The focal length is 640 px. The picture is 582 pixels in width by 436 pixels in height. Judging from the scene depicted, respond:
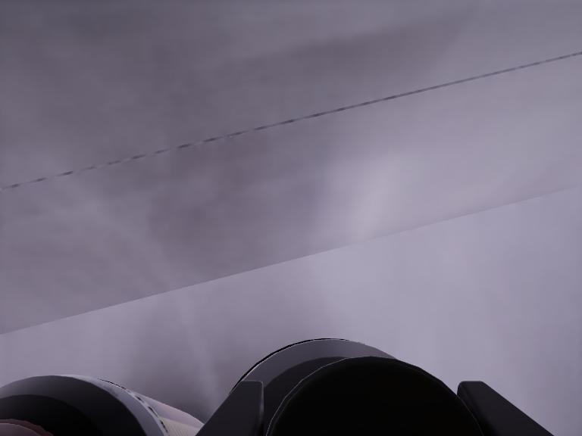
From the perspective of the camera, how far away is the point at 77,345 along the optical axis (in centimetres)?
35.0

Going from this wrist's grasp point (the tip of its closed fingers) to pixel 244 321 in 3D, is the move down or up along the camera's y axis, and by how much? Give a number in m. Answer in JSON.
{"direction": "down", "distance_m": 0.023}

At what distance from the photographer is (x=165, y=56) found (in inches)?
6.27

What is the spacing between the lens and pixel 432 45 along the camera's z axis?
0.618 ft

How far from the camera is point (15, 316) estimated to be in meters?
0.328

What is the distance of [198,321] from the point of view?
35.5cm

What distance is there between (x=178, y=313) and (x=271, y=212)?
10.6 centimetres

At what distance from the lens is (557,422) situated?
0.339m

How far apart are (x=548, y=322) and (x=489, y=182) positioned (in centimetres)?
9.1

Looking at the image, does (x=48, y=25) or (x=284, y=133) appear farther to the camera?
(x=284, y=133)

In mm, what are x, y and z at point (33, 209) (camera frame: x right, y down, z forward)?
(-88, -3, 219)

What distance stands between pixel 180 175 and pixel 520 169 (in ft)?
0.603

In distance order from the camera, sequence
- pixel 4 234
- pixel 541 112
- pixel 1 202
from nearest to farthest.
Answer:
pixel 1 202 → pixel 4 234 → pixel 541 112

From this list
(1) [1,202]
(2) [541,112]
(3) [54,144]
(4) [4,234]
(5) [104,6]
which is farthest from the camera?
(2) [541,112]

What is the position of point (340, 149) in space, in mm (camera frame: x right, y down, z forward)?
(19, -26, 241)

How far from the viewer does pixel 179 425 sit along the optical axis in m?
0.235

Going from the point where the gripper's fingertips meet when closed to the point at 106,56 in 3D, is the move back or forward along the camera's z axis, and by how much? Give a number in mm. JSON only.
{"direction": "forward", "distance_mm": 37}

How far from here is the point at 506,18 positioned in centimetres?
18.5

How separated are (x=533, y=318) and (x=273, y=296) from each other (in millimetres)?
146

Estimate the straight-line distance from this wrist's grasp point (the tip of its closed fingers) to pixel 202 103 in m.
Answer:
0.102

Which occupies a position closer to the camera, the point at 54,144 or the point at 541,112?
the point at 54,144

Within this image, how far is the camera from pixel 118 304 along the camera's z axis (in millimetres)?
357

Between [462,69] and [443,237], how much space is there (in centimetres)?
17.9

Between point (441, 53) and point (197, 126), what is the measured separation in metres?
0.077

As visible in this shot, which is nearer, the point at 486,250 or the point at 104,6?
the point at 104,6

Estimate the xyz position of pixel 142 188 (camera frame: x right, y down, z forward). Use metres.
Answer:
(-0.053, -0.011, 0.226)

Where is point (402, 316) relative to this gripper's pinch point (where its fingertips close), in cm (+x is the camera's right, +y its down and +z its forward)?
(5.1, 2.1, 24.0)
